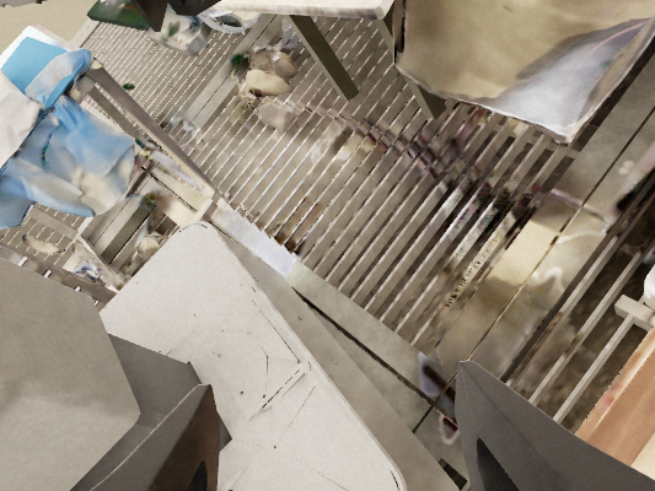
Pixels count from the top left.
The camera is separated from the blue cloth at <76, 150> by 868 millimeters.
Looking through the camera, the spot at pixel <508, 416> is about 82 millimeters away.
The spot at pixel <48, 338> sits 418 millimeters from the camera.
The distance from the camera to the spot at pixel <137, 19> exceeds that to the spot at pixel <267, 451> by 1109 millimeters.
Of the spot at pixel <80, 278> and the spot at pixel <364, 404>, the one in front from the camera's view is the spot at pixel <364, 404>.
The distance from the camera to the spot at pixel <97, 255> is 1216 millimeters.
